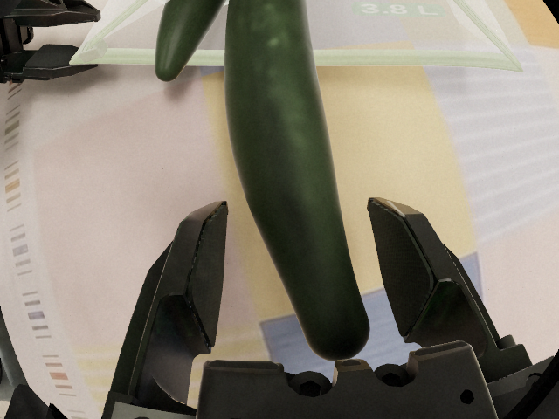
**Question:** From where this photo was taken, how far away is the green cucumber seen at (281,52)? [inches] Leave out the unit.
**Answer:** 3.7

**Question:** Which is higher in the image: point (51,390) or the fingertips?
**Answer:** The fingertips

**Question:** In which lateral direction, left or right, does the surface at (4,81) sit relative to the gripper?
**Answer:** left

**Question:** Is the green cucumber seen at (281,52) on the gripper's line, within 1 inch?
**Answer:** No

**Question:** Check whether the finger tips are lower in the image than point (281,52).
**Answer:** Yes

